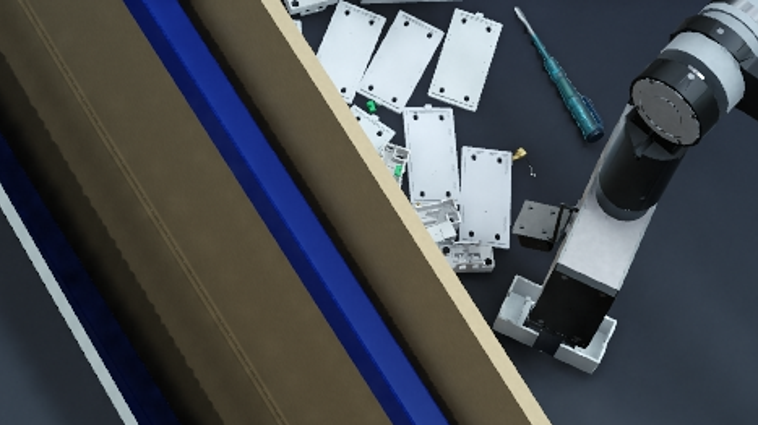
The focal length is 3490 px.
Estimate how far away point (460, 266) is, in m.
2.445
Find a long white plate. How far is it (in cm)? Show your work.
Pixel: (468, 46)
Endpoints: (441, 51), (488, 66)
Apparent span = √((488 - 441)² + (66 - 51)²) = 49 px
Actual span ≈ 3.6 cm
Depth = focal length × actual span / apparent span = 3490 × 3.6 / 49 = 256.4 cm
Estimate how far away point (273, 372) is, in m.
2.332
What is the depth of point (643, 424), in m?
2.427
